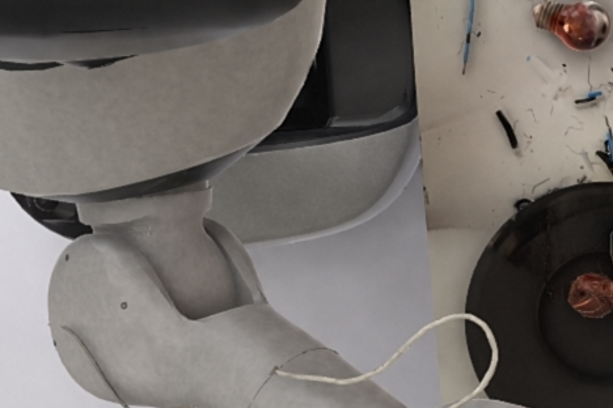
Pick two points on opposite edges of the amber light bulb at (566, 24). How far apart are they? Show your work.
Real span ≈ 6.4 cm
Endpoints: (536, 24), (610, 26)
Span in pixels = √((610 − 536)² + (26 − 24)²) = 74 px
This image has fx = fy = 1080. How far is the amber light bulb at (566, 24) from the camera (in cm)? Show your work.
Distance = focal length × real span ÷ span in pixels = 1080 × 6.4 ÷ 74 = 93.4 cm
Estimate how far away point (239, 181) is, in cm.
167.1
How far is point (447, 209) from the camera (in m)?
1.012
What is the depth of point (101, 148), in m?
0.673
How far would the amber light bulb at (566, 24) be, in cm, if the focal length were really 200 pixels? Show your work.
Distance = focal length × real span ÷ span in pixels = 200 × 6.4 ÷ 74 = 17.3 cm
